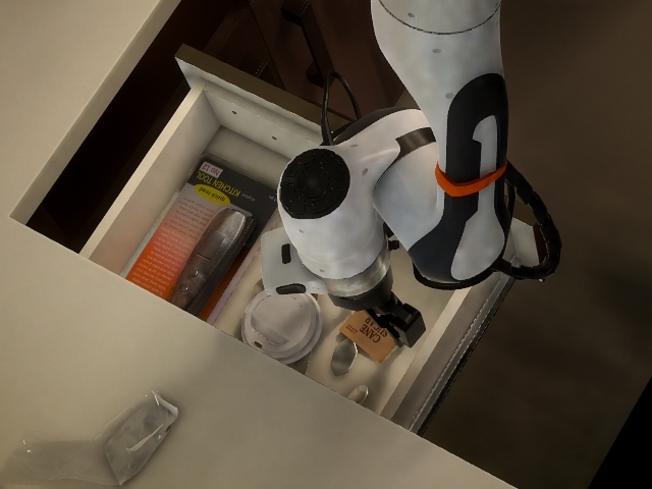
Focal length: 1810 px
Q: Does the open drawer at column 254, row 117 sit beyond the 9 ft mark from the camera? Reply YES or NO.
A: NO
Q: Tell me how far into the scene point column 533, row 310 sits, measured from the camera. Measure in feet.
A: 9.0
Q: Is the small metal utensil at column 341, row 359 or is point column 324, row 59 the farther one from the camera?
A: point column 324, row 59
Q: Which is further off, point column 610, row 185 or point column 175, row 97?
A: point column 610, row 185
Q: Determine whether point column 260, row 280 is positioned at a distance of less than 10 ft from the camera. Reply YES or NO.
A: YES
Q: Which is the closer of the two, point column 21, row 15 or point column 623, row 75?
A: point column 21, row 15
